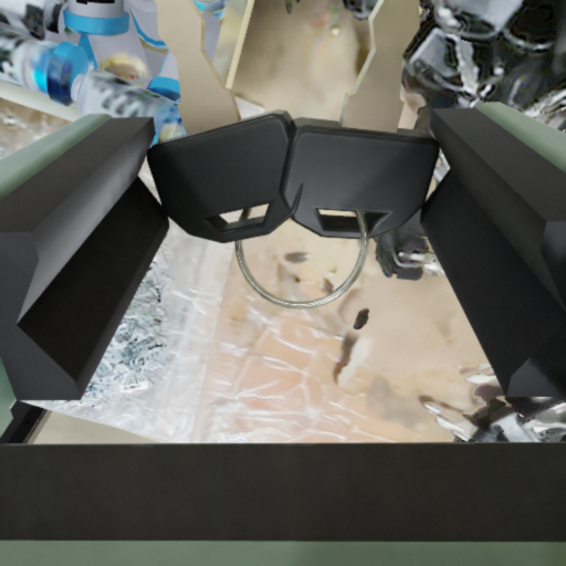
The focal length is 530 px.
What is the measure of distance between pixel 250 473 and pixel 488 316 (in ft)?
0.17

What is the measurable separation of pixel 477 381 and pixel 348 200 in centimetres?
18.2

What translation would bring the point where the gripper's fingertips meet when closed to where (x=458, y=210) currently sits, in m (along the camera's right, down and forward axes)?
(0.027, 0.010, -0.014)

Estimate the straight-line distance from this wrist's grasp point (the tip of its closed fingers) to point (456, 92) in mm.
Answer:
106

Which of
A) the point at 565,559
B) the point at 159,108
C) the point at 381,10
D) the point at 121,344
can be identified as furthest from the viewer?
the point at 121,344

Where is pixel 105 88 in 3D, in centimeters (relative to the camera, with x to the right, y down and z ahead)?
(-4.7, -5.1, 14.0)

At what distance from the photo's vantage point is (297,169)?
8.8 centimetres

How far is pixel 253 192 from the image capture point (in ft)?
0.30

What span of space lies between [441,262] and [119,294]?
0.05m

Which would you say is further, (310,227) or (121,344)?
(121,344)

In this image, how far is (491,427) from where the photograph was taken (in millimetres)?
248

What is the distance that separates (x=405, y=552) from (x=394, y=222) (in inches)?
3.20

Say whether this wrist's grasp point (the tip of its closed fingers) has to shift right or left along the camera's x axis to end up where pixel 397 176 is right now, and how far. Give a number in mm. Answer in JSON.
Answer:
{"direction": "right", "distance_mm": 18}

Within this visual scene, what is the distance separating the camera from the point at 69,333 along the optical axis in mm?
63

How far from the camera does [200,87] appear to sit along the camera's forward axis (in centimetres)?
8.7

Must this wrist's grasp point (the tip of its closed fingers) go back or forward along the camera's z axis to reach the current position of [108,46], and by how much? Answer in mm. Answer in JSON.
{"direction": "forward", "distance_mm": 50}

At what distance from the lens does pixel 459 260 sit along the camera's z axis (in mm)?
79

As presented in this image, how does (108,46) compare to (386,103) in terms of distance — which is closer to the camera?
(386,103)

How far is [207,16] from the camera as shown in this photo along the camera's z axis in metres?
0.15

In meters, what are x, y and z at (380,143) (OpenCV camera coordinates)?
(0.016, -0.023, 0.087)

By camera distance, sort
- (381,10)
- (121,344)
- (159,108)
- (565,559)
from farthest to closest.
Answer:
(121,344) → (159,108) → (381,10) → (565,559)

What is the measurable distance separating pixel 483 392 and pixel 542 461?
24.3cm

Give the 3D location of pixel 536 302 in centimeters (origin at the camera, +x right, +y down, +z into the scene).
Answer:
(2.8, 0.2, 6.0)

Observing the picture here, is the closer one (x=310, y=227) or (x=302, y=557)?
(x=302, y=557)

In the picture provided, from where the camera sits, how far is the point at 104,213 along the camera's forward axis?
3.17 inches

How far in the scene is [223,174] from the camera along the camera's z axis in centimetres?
9.1

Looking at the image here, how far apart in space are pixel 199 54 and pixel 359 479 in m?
0.08
